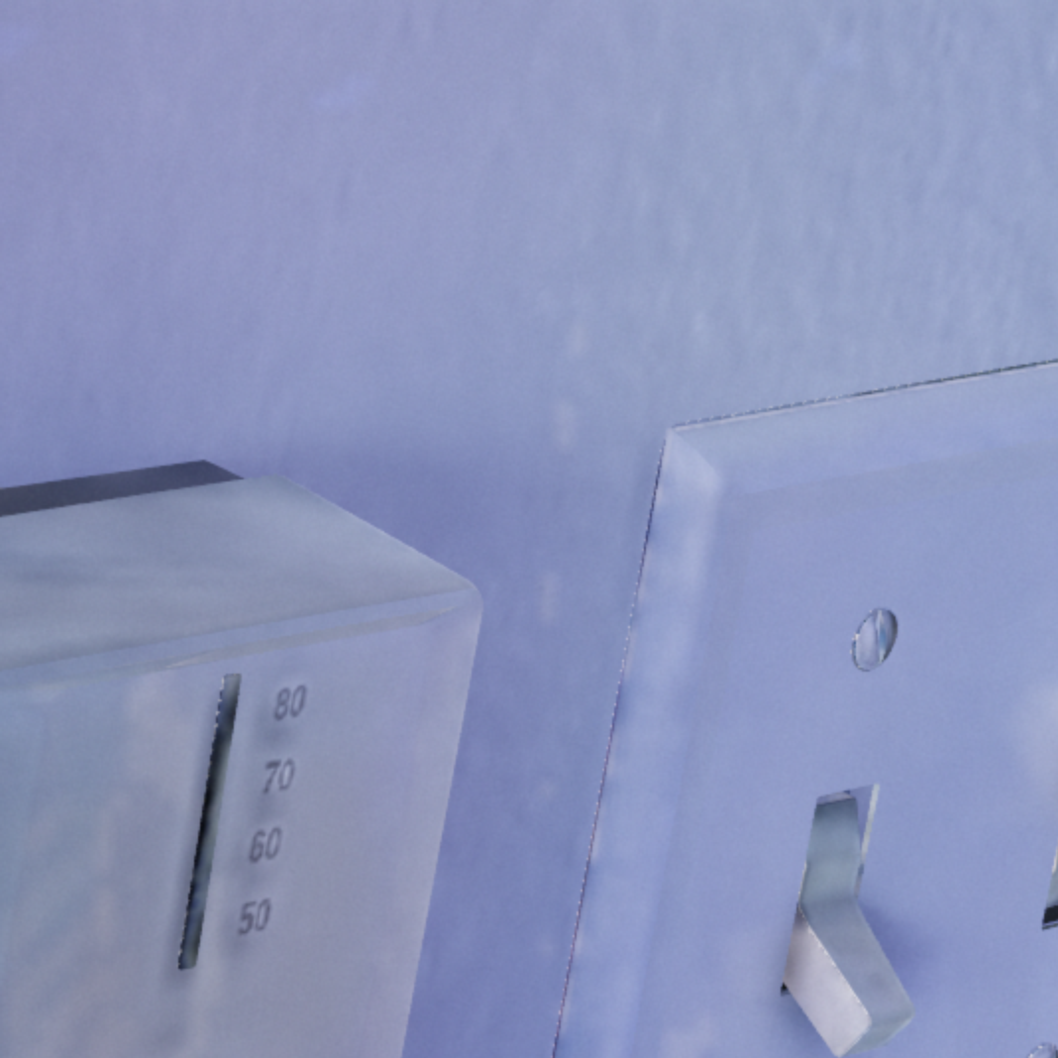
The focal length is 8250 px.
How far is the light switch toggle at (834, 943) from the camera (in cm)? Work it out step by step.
Actual size ≈ 2.3 cm
Opposite edges: (808, 850), (865, 1051)
Size in pixels = √((865 - 808)² + (1051 - 850)²) = 209 px
Distance = focal length · actual size / size in pixels = 8250 · 2.3 / 209 = 90.8 cm
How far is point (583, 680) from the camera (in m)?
0.871
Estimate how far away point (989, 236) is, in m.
0.899
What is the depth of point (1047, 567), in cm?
91.9
